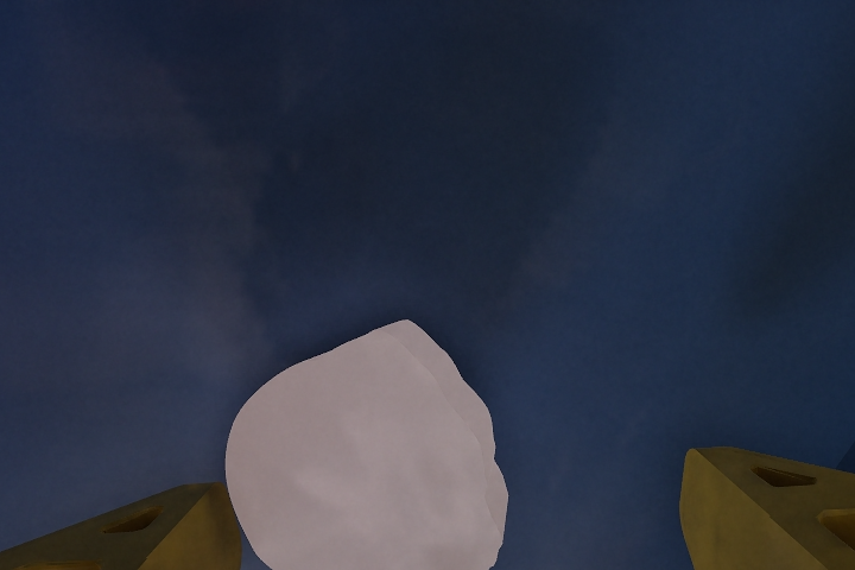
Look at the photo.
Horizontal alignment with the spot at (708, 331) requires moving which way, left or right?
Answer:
Right for the spot at (708, 331).
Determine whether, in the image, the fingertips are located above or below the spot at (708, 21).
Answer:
In the image, the fingertips are below the spot at (708, 21).
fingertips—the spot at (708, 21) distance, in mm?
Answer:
The spot at (708, 21) is 67 millimeters away.
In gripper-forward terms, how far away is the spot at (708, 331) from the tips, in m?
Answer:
About 0.01 meters, forward only.
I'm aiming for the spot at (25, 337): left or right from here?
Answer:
Left, I think.
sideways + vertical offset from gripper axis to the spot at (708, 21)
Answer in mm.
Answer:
It's 27 millimeters right and 60 millimeters up in the gripper's frame.
